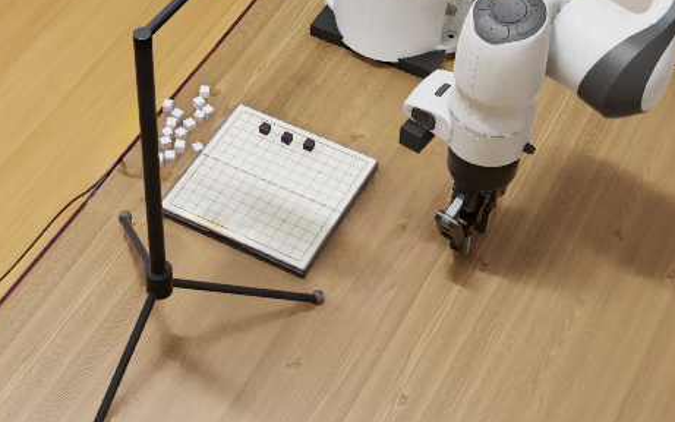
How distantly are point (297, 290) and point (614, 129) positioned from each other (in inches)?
18.18

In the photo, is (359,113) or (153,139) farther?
(359,113)

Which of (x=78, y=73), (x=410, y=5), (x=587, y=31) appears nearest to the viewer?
(x=587, y=31)

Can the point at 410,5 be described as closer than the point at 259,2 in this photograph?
Yes

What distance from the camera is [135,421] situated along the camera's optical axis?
1.419 metres

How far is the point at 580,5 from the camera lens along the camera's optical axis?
4.484ft

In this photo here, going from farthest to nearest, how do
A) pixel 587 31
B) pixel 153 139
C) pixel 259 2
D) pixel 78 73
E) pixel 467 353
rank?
pixel 78 73 > pixel 259 2 > pixel 467 353 > pixel 587 31 > pixel 153 139

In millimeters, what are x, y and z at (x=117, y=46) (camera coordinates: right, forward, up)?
(-451, 2847, 338)

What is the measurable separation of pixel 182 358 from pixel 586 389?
423 mm

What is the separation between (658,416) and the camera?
145.9cm

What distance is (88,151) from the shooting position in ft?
8.714

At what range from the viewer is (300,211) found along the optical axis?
1589 millimetres

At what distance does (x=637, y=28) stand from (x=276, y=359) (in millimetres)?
500

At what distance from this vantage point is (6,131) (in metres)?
2.679

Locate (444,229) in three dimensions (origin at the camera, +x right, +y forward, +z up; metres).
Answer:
(0.114, 1.498, -0.019)

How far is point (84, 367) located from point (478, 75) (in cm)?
50.9

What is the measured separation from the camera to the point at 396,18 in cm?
171.7

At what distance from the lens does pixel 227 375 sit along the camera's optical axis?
57.51 inches

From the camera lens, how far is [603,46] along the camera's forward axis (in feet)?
4.410

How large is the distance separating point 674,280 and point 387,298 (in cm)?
32.2

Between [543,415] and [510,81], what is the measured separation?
0.358 m

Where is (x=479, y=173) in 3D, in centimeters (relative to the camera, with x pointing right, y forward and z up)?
(14.5, 144.2, 3.8)

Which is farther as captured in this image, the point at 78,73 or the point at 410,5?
the point at 78,73
